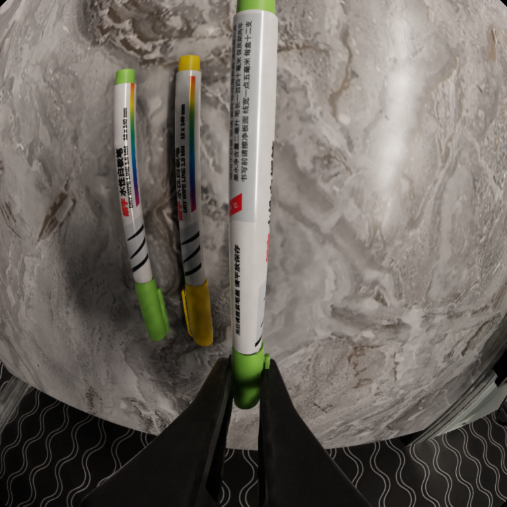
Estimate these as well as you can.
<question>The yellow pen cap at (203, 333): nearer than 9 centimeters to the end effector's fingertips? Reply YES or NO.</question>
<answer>YES</answer>
